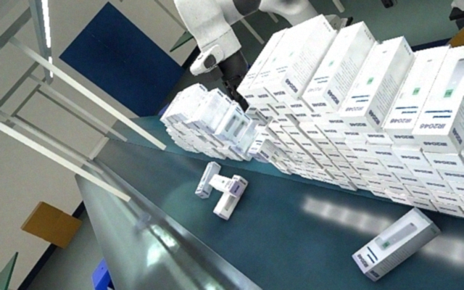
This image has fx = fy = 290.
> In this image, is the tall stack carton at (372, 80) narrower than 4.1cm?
no
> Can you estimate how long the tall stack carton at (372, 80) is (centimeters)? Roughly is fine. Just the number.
18
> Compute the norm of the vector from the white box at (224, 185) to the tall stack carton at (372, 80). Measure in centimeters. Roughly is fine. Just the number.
72
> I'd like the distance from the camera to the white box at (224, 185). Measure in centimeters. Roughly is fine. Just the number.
111
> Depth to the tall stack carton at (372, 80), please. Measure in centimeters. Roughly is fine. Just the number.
49
